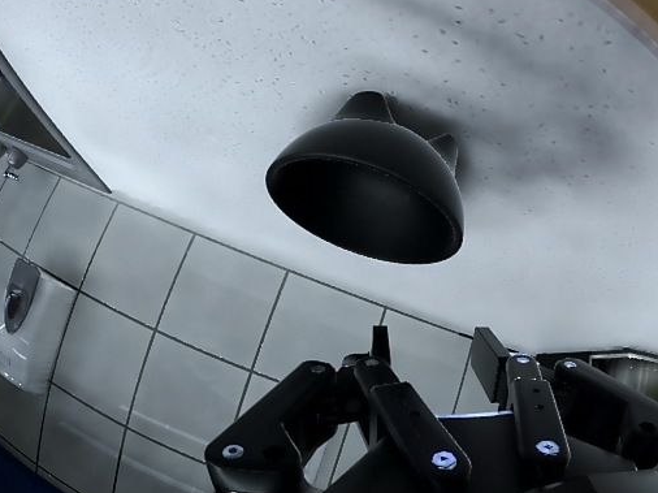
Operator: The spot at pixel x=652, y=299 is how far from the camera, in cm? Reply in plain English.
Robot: The camera sees the spot at pixel x=652, y=299 at a depth of 24.9 cm.
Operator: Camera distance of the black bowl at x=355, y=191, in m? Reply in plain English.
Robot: The black bowl at x=355, y=191 appears at a camera distance of 0.260 m.
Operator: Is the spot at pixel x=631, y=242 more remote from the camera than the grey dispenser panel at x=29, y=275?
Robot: Nope.
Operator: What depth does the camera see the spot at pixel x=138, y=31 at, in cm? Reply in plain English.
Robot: From where the picture was taken, the spot at pixel x=138, y=31 is about 19.8 cm away.
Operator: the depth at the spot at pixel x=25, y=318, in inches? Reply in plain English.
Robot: The estimated depth of the spot at pixel x=25, y=318 from the camera is 19.5 in.
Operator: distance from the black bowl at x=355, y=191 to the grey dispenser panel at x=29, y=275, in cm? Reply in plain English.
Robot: The black bowl at x=355, y=191 and the grey dispenser panel at x=29, y=275 sit about 63.8 cm from each other.
